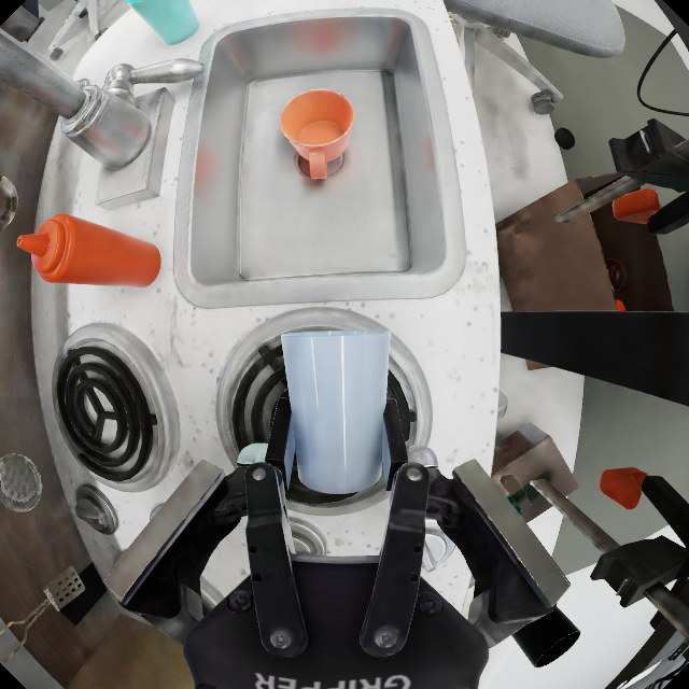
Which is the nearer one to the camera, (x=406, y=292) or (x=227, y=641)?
(x=227, y=641)

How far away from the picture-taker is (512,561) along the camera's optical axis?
0.239 ft

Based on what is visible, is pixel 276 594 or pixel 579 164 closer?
pixel 276 594

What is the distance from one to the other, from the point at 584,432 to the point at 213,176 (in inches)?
41.22

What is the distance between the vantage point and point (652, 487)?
186mm

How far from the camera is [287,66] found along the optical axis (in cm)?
22.1

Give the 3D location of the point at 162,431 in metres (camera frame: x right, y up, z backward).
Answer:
(-0.122, -0.058, -0.187)

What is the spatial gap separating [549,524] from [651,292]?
0.763 m

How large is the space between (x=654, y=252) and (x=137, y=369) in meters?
0.976

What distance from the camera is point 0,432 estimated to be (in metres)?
0.151

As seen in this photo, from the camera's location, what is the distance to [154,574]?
2.66 inches

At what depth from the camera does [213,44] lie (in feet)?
0.552

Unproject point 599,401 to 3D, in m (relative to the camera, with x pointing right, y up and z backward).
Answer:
(0.754, -0.167, -0.740)

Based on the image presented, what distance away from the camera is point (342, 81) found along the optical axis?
0.233 m

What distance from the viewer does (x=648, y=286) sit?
0.561 m

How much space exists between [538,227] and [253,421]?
0.705 meters

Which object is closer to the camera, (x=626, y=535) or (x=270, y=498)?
(x=270, y=498)
